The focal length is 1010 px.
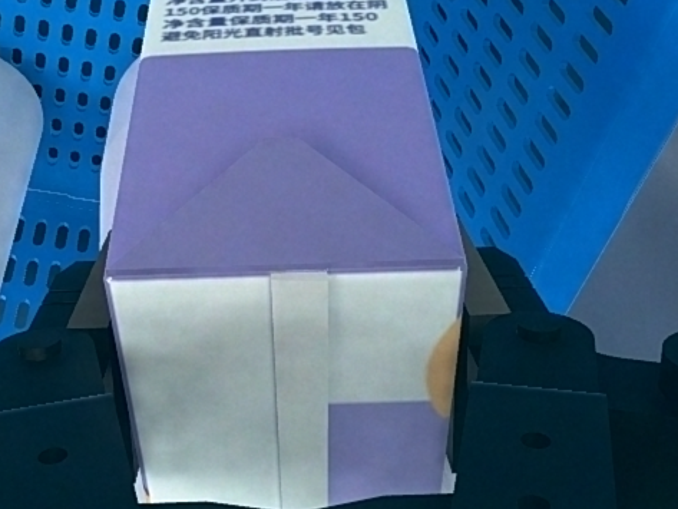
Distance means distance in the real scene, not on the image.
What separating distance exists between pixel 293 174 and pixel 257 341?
2.0 centimetres

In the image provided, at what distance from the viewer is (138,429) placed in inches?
4.91

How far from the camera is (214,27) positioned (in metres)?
0.15

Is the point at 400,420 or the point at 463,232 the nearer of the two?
the point at 400,420

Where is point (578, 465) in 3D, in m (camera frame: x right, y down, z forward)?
(0.019, 0.017, 0.083)

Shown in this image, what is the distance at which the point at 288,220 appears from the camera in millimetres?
113

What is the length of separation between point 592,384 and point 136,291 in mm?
48

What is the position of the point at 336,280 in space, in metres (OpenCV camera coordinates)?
(0.000, 0.003, 0.109)

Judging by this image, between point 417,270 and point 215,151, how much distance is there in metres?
0.03

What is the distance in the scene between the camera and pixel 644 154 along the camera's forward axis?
9.16 inches

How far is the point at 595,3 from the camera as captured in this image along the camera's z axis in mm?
231

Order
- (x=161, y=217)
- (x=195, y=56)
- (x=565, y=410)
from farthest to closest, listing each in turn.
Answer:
1. (x=195, y=56)
2. (x=161, y=217)
3. (x=565, y=410)

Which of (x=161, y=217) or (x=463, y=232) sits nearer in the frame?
(x=161, y=217)

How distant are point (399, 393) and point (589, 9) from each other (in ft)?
0.47

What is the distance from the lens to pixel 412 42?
0.472 feet

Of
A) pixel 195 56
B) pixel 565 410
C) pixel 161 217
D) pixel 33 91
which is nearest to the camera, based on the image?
pixel 565 410

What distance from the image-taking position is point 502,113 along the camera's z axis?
26.9 centimetres

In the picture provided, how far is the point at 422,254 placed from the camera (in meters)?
0.11

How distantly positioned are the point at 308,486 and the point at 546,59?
0.493 ft

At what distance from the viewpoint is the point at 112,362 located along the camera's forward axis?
0.12 meters

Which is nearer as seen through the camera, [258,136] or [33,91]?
[258,136]

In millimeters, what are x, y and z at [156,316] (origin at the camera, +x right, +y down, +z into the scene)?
(-20, 7, 111)

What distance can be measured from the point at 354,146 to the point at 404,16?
0.03 meters
